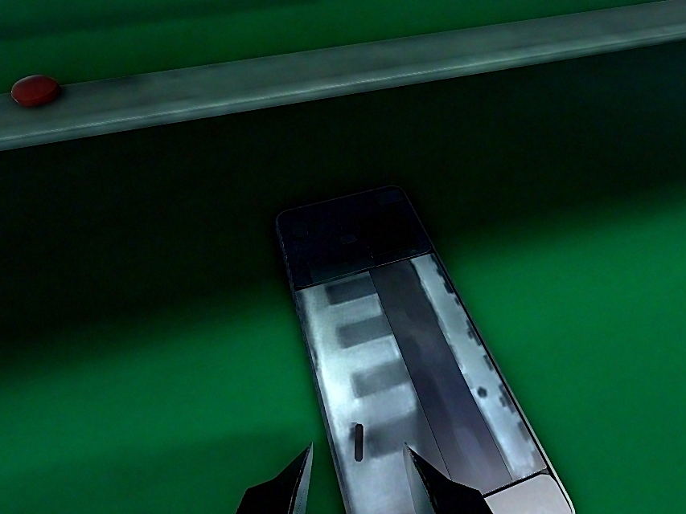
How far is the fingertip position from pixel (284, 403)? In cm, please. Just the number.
3.8
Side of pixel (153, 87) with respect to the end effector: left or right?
left
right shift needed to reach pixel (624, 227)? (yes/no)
yes
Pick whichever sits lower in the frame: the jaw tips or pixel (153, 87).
the jaw tips
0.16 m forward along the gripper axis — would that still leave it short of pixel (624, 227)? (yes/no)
no
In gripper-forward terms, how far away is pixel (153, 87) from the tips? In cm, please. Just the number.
11.4
